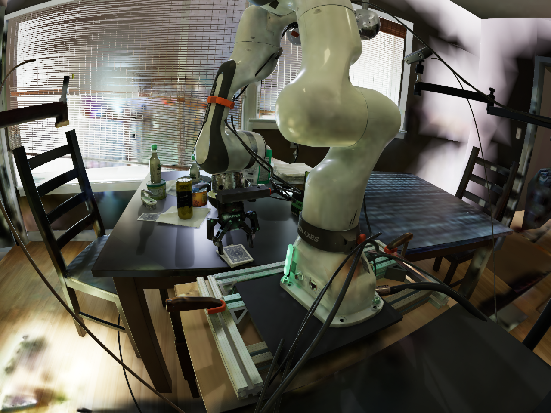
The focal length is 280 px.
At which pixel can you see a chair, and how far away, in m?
[73, 274], 1.004 m

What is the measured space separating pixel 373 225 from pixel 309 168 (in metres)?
0.476

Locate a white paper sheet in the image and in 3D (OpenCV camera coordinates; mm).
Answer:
(192,222), at (-289, 56, 944)

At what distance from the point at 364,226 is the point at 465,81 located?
26.87 inches

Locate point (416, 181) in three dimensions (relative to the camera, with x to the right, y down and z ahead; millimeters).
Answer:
(937, -165, 1691)

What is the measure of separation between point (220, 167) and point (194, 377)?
1.540 feet

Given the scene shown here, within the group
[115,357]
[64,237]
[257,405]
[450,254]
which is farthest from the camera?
[450,254]

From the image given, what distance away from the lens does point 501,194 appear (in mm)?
1393

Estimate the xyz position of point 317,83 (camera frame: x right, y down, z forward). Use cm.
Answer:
(6.1, -17.6, 37.1)

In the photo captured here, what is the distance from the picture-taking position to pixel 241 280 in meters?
0.555

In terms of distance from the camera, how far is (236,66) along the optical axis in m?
0.545

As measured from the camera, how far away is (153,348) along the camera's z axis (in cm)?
86.1

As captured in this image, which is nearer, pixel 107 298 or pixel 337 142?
pixel 337 142

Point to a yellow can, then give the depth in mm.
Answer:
[184, 194], 919 mm

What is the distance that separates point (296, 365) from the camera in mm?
325

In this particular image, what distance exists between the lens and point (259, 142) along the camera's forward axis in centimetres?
65.5

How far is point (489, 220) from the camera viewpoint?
3.792ft

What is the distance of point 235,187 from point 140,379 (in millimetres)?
536

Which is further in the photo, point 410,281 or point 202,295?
point 410,281

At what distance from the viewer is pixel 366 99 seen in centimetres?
40.9
